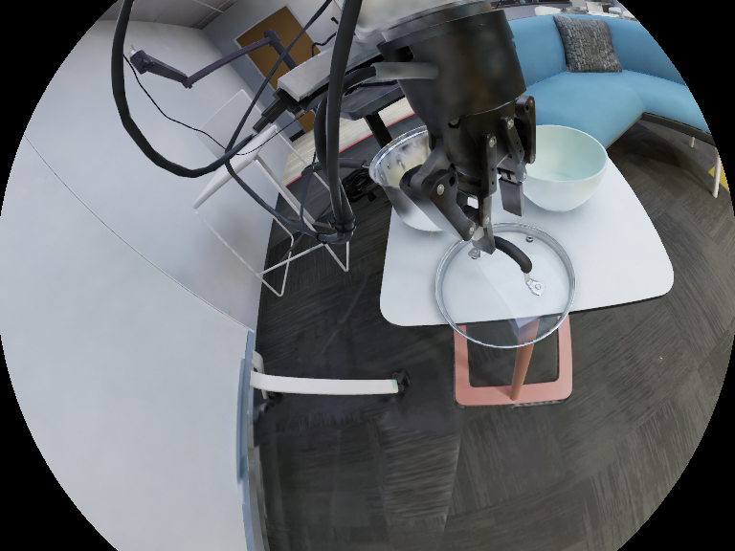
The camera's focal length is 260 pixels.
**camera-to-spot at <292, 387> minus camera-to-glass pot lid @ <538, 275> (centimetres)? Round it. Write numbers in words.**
Forty-five centimetres

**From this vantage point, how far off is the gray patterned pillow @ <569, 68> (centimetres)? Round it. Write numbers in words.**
Seventy-three centimetres

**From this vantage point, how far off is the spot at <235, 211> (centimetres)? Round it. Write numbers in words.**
One hundred seventy-five centimetres

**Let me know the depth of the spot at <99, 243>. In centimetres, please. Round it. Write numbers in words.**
Thirty-three centimetres

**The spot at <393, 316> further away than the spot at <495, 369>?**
No

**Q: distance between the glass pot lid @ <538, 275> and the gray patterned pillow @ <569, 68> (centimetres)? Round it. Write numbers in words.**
One hundred fifty-one centimetres

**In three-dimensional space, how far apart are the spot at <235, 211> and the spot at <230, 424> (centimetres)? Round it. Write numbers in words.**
One hundred sixty-six centimetres

